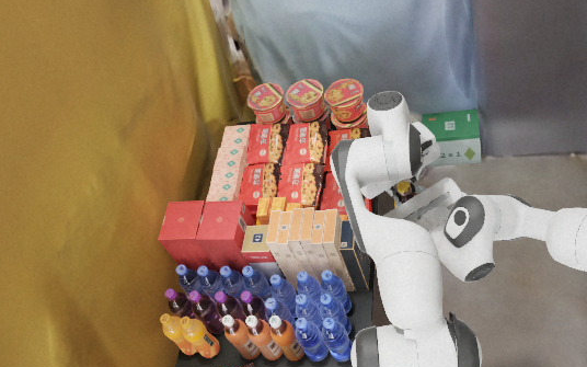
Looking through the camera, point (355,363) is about 106cm away.
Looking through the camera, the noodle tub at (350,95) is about 212cm away.
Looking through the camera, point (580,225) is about 106cm away.
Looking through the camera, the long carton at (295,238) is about 173cm away.
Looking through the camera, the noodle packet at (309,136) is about 214cm away.
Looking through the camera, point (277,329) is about 169cm away.
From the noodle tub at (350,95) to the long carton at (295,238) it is 63cm.
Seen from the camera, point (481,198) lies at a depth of 127cm.
